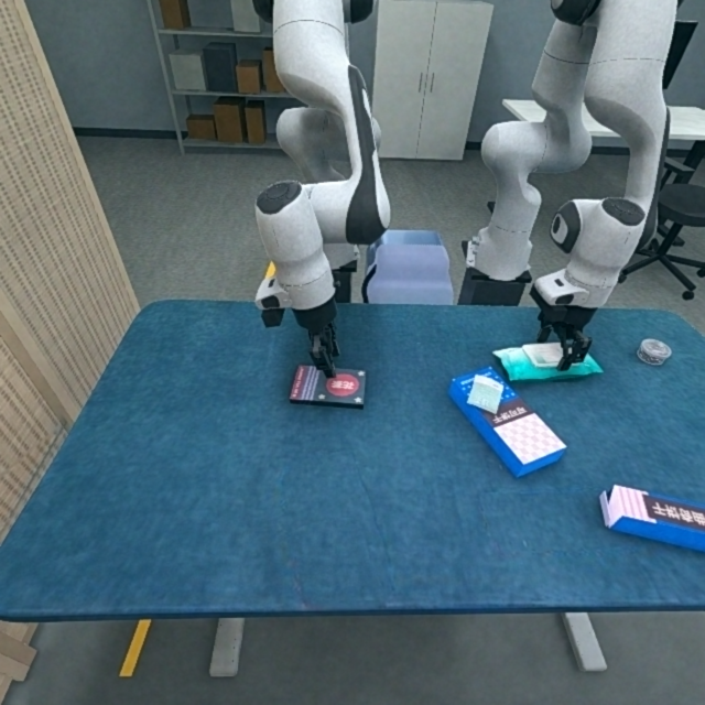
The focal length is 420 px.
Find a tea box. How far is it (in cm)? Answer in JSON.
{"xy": [323, 393], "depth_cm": 84.6}
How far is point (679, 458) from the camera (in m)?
0.785
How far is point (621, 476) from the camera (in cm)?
75.2
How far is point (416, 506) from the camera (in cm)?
69.5
